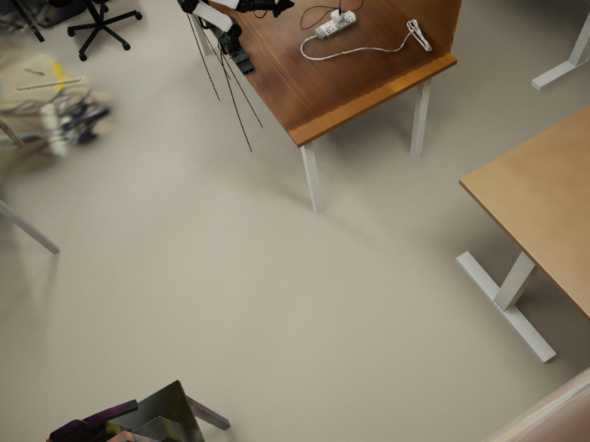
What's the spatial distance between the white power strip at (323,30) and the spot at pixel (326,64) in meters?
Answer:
0.20
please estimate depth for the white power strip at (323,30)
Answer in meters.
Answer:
2.33
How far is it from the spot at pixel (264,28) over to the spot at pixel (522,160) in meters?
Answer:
1.36
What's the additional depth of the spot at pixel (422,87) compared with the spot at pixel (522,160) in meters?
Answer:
0.44
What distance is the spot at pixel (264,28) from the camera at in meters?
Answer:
2.44
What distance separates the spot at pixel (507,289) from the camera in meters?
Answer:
2.15
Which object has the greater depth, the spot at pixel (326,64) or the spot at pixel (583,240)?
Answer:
spot at pixel (326,64)
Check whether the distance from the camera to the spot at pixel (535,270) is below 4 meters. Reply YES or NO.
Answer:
YES
